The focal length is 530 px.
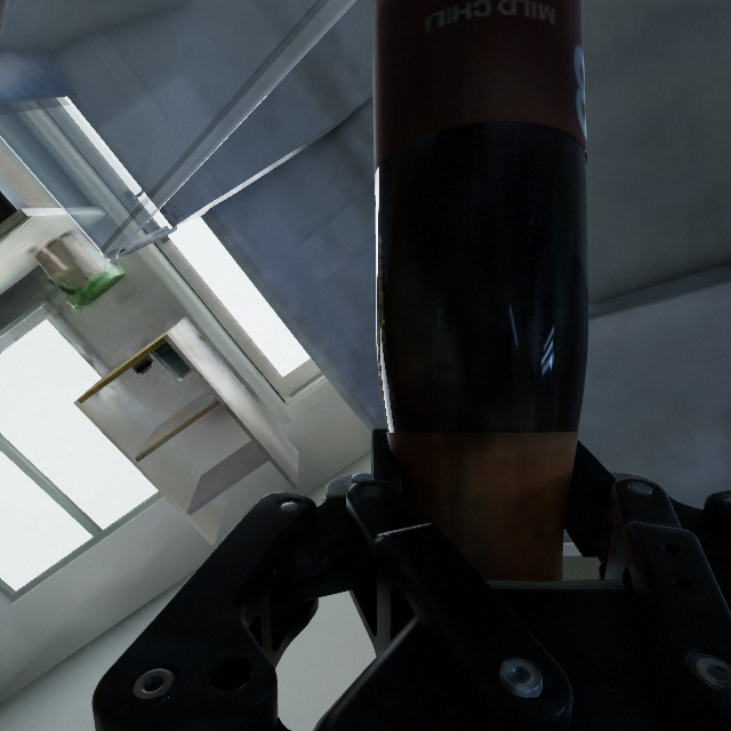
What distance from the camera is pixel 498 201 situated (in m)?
0.125

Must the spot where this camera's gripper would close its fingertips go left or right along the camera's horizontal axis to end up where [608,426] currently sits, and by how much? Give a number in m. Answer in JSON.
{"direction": "right", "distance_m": 0.083}

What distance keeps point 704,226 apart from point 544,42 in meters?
0.219

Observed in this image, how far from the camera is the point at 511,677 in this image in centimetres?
6.6

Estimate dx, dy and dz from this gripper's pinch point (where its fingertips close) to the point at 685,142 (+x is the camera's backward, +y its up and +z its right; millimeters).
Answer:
(-104, 144, 134)

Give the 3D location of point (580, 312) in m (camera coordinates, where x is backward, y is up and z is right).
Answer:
(-0.133, 0.013, 0.054)

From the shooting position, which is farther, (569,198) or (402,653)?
(569,198)

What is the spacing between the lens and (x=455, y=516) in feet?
0.421

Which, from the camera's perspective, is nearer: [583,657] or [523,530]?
[583,657]

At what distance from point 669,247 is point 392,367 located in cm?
25.1

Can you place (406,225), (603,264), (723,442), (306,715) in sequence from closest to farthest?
(406,225)
(723,442)
(603,264)
(306,715)

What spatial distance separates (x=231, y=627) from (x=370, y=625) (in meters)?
0.039

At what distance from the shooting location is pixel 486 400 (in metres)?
0.124

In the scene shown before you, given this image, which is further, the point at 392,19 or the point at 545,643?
the point at 392,19

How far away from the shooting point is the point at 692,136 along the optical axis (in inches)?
10.63

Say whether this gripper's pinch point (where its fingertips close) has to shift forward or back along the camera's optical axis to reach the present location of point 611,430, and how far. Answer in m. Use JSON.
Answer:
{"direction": "forward", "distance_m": 0.077}

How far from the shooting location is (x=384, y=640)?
0.102 meters

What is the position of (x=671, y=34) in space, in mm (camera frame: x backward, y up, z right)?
(-250, 156, 144)

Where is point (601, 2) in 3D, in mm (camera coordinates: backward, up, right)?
(-256, 175, 114)

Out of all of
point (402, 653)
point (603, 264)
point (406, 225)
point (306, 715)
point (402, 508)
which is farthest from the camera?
point (306, 715)

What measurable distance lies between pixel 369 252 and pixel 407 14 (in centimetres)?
24.6

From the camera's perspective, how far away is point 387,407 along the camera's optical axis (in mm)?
144

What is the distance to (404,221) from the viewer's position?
0.444ft

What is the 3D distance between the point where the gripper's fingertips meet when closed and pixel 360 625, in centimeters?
166.9

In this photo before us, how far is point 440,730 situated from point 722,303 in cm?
28.2

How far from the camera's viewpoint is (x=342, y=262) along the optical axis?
36.5 centimetres

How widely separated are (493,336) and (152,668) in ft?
0.302
